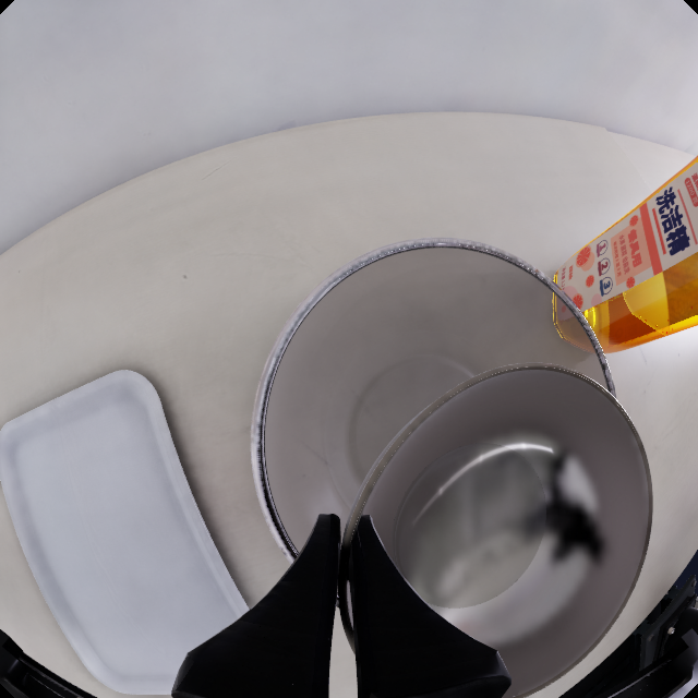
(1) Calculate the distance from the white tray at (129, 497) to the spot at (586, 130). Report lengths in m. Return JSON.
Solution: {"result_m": 0.750}
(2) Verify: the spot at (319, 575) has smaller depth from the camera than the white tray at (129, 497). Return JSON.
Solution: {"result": true}
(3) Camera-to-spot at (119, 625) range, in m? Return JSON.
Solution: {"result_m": 0.155}
